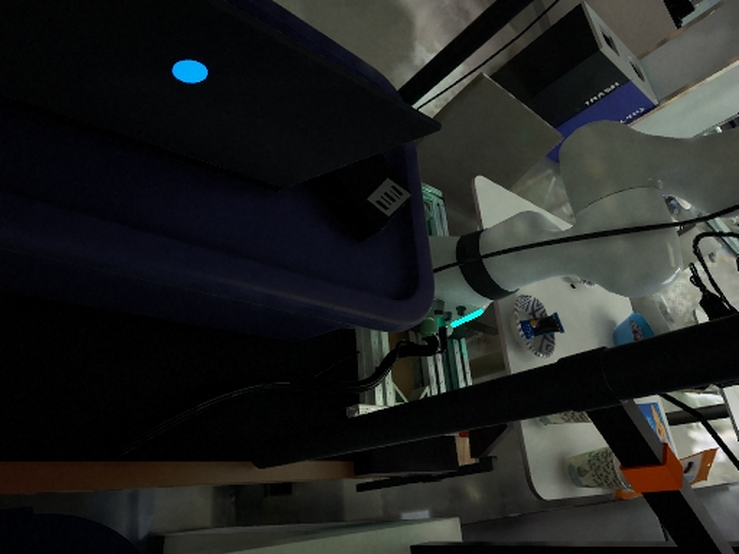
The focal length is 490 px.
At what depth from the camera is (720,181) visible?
0.59 metres

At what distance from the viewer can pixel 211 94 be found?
12.44 inches

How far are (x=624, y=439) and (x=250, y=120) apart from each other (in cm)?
33.3

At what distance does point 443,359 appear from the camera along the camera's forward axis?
0.91m

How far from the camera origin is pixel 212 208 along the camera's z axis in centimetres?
44.6

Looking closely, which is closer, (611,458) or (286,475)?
(286,475)

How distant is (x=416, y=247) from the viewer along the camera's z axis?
0.61 meters

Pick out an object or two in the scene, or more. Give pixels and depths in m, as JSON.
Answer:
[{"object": "patterned paper bowl", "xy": [530, 305], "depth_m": 1.124}]

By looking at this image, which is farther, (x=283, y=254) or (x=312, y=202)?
(x=312, y=202)

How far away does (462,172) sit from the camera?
1573mm

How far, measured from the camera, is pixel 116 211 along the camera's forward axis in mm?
385

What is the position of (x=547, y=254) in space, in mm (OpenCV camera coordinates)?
(254, -32, 691)

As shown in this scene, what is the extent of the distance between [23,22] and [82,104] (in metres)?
0.09

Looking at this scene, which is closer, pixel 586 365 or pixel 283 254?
pixel 586 365

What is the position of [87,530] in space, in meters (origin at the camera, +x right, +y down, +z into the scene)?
(-0.405, 0.363, 0.696)

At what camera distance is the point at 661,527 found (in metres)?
1.72

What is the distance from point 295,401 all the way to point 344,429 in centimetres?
21.1

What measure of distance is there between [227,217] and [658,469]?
0.39 meters
